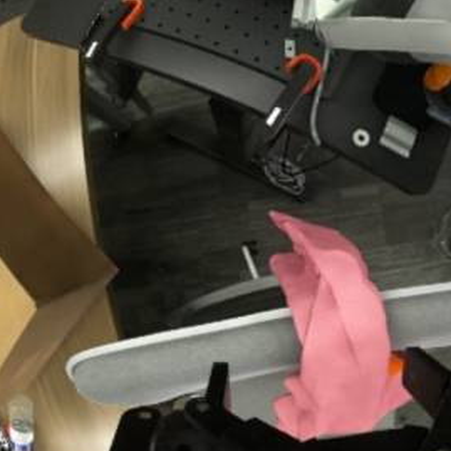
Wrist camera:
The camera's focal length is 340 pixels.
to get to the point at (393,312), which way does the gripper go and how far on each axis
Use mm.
right 77, up 1 and forward 78
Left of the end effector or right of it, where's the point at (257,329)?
left
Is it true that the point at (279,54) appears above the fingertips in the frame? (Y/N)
Y
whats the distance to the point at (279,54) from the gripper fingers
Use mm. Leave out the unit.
321
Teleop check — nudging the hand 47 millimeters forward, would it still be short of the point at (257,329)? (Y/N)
Y
